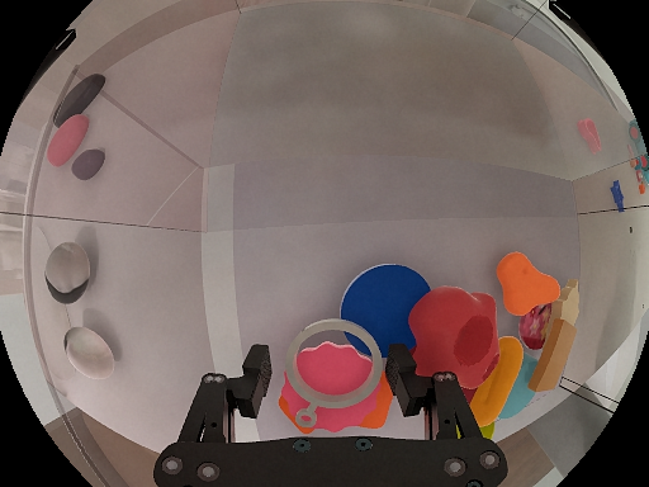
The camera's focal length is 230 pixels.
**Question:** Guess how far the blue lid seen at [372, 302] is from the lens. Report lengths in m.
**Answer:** I'd estimate 0.11 m.

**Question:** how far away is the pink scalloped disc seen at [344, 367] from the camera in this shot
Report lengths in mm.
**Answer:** Approximately 108 mm.

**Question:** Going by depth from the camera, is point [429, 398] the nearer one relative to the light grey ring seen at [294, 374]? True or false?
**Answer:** true

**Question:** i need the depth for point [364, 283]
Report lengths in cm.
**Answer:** 11 cm from the camera.

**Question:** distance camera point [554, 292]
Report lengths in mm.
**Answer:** Around 106 mm.

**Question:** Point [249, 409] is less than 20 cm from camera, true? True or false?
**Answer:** true

